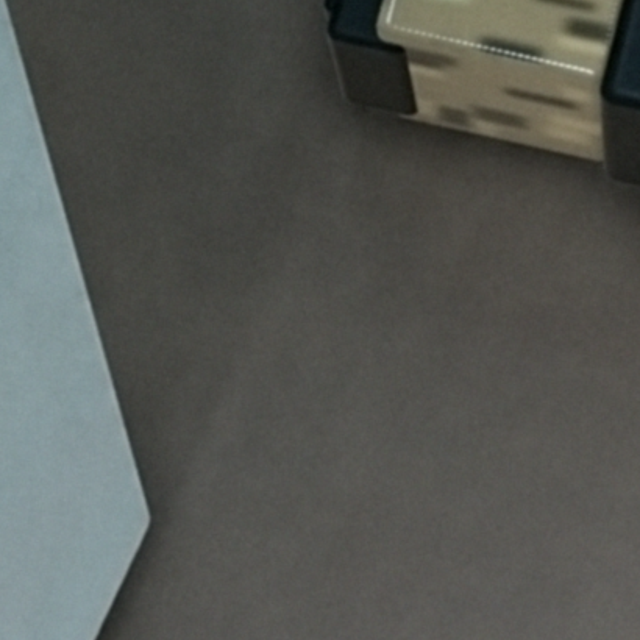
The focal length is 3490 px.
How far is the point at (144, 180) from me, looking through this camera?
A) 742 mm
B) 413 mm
B
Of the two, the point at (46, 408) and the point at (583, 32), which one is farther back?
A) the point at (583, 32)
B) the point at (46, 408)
A
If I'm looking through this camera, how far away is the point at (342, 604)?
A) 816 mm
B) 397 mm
B
